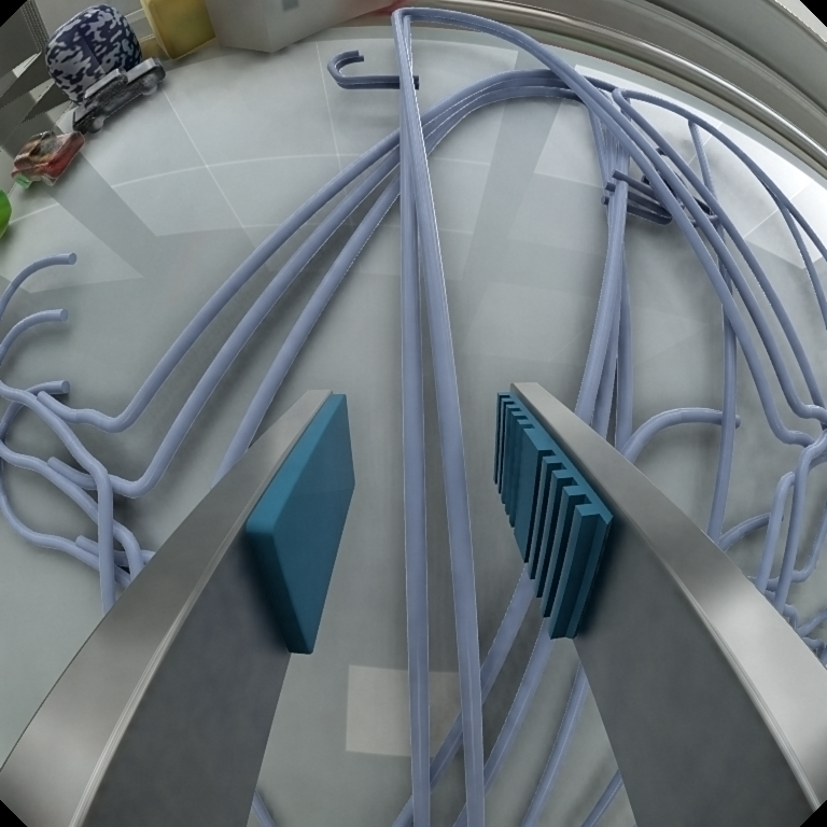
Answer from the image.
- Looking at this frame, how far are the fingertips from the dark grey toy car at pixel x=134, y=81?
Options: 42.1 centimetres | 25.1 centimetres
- 25.1 centimetres
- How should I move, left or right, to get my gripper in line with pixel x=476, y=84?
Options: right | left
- right
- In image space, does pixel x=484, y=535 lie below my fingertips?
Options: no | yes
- yes
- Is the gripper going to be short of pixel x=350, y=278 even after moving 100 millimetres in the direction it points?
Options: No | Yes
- No
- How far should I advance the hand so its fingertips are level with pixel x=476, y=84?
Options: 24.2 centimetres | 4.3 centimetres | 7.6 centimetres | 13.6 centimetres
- 7.6 centimetres
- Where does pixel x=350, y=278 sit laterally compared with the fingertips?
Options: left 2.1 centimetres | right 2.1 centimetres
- left 2.1 centimetres
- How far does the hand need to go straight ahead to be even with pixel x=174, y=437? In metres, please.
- 0.012 metres.
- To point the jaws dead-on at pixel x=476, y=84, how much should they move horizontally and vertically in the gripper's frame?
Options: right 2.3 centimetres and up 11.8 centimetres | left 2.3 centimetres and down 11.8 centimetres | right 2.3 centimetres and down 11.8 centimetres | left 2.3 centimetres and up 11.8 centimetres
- right 2.3 centimetres and up 11.8 centimetres
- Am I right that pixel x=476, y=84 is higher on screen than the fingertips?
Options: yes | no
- yes
